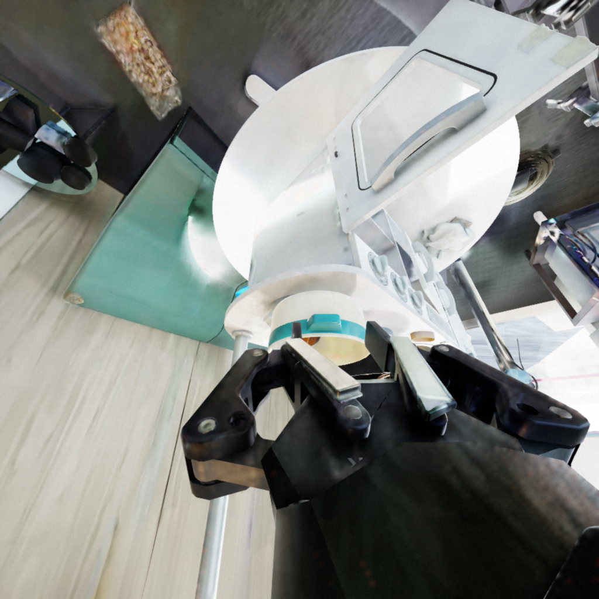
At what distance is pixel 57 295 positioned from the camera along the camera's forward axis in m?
1.02

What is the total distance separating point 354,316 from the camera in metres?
0.24

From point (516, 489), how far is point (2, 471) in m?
1.43

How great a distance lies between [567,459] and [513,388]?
0.02 meters

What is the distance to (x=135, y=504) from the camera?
39.77 inches

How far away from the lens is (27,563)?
2.459 ft

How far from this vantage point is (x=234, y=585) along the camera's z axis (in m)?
1.23

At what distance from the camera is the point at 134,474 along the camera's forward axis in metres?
1.04

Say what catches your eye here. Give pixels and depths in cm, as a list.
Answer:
- toy kitchen [424,117]: 29.6 cm
- white cloth [444,245]: 76.9 cm
- dark short cylinder [75,176]: 94.2 cm

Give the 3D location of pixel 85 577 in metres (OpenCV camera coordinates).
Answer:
(-0.825, 1.071, 0.837)

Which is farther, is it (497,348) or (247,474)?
(497,348)

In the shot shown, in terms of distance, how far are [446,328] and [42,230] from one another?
1.74 meters

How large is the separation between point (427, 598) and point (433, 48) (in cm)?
52.6

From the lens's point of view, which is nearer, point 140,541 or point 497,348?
point 140,541

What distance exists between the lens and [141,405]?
114.5 centimetres

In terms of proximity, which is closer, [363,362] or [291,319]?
[291,319]

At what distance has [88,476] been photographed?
3.024 ft

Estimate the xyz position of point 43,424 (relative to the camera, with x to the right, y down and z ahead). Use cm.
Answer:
(-102.6, 50.1, 86.9)
